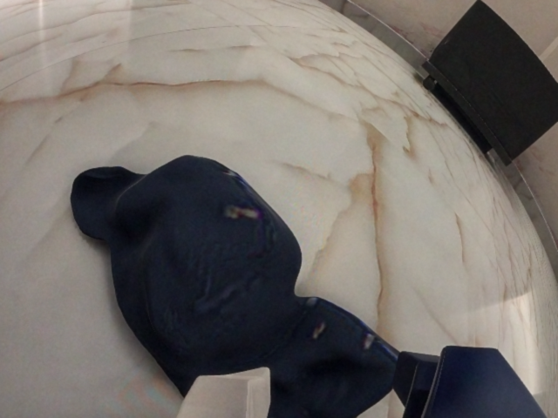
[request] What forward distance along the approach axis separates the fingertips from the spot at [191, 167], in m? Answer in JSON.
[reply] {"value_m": 0.042}
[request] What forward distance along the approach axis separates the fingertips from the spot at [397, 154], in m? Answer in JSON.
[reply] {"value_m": 0.234}
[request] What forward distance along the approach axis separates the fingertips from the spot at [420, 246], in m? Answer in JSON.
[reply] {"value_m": 0.159}
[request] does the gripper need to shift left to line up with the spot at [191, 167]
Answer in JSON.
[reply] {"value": true}
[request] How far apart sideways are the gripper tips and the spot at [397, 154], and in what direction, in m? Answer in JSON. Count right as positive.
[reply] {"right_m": 0.144}
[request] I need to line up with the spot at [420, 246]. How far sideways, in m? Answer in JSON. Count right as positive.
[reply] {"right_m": 0.129}
